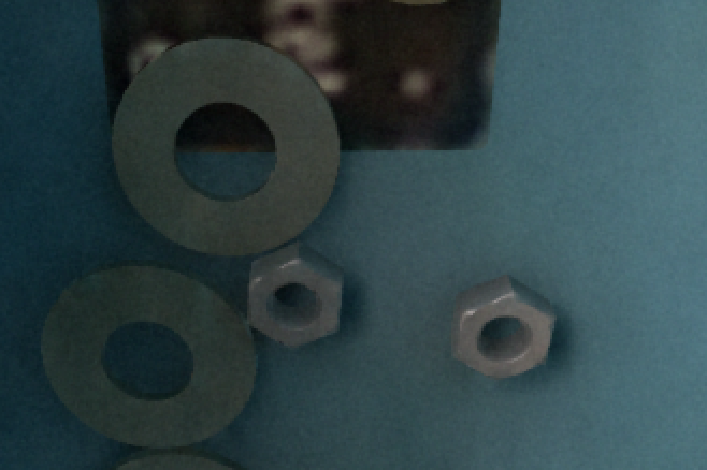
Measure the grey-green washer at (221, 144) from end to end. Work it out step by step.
Actual size ≈ 2.3 cm
Edge pixels: (112, 144), (339, 144)
Size in pixels = 339 - 112 = 227 px
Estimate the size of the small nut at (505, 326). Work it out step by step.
Actual size ≈ 1.1 cm
Edge pixels: (451, 348), (552, 308)
Size in pixels = √((552 - 451)² + (348 - 308)²) = 109 px
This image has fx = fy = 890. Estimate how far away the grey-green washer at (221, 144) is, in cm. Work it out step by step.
Distance = focal length · actual size / size in pixels = 890 · 2.3 / 227 = 9.0 cm
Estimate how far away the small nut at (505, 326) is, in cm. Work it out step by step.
Distance = focal length · actual size / size in pixels = 890 · 1.1 / 109 = 9.0 cm
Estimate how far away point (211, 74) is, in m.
0.088
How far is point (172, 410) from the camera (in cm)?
10.8
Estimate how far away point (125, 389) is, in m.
0.108
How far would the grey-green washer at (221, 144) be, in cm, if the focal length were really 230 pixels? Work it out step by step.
Distance = focal length · actual size / size in pixels = 230 · 2.3 / 227 = 2.3 cm
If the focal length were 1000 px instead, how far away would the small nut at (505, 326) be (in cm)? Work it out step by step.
Distance = focal length · actual size / size in pixels = 1000 · 1.1 / 109 = 10.1 cm
